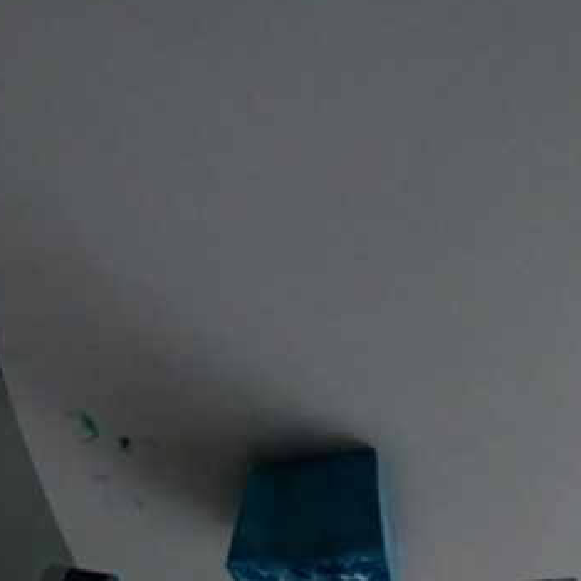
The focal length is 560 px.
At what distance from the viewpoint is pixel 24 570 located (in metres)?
1.447

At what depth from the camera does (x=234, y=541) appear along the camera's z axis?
0.599ft

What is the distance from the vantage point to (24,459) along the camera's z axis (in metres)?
1.252

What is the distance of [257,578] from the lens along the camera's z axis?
173 mm

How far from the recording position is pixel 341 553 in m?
0.166

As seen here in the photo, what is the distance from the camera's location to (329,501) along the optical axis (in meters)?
0.191

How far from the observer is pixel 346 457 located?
212 mm

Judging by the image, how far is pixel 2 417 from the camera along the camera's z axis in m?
1.209

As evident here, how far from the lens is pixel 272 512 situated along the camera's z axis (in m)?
0.193
